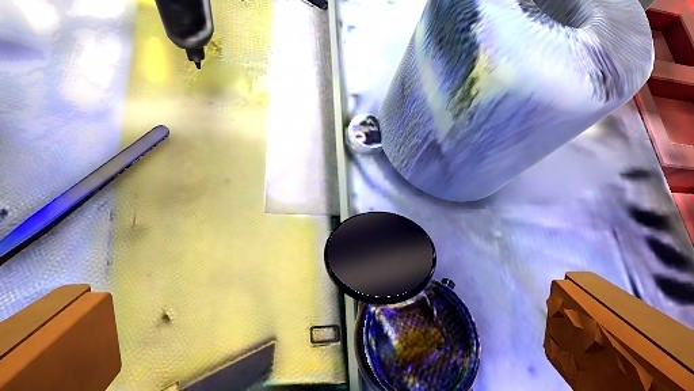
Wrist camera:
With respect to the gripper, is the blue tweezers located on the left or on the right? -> Left.
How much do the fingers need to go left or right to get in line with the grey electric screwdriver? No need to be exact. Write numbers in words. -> Three inches left.
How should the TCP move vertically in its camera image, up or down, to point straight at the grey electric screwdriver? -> Up.
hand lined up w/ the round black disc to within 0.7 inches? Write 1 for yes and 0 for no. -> 0
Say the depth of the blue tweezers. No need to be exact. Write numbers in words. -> Eight inches.
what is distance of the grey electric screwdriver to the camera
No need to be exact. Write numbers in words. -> Nine inches.
